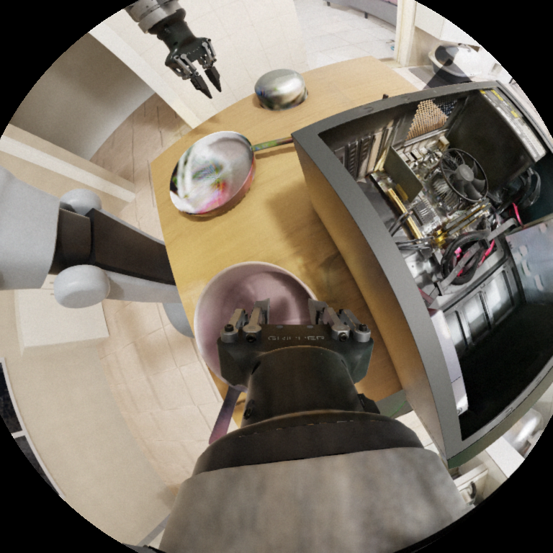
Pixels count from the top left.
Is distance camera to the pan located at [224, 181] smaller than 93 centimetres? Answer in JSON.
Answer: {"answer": true}
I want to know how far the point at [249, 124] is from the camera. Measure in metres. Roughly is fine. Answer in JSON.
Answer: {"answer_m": 0.40}
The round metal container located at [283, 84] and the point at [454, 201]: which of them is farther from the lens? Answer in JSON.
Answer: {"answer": "round metal container located at [283, 84]"}
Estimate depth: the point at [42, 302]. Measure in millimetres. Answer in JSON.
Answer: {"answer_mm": 916}
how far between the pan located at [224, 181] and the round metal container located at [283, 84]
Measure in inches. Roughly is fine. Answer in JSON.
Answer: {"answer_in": 10}
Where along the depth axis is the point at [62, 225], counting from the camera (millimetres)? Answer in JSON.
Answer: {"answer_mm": 264}
